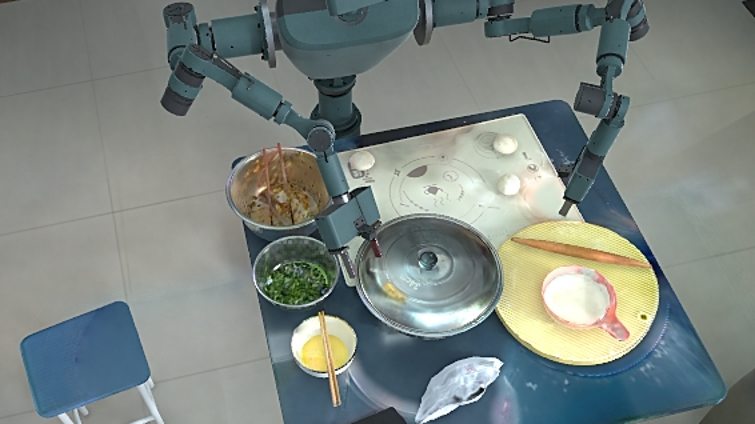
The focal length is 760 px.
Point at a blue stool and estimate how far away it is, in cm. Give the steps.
Pixel: (76, 344)
Edges: (36, 407), (150, 369)
Apparent size = √((150 - 36)² + (407 - 369)²) = 120 px
Physical size ≈ 31.8 cm
Distance = focal length × physical size / apparent size = 760 × 31.8 / 120 = 201.4 cm
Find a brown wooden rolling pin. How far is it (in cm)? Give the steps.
Pixel: (568, 248)
Edges: (511, 238), (650, 266)
Apparent size = √((650 - 511)² + (266 - 238)²) = 142 px
Physical size ≈ 33.8 cm
Distance = focal length × physical size / apparent size = 760 × 33.8 / 142 = 180.9 cm
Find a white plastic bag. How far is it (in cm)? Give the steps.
Pixel: (455, 394)
Edges: (421, 401), (501, 364)
Apparent size = √((501 - 421)² + (401 - 364)²) = 88 px
Physical size ≈ 19.9 cm
Distance = focal length × physical size / apparent size = 760 × 19.9 / 88 = 171.9 cm
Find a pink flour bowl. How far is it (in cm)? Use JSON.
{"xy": [576, 298], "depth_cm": 178.3}
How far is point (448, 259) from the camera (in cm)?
175.8
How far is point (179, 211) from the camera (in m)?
3.038
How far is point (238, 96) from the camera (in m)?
1.524
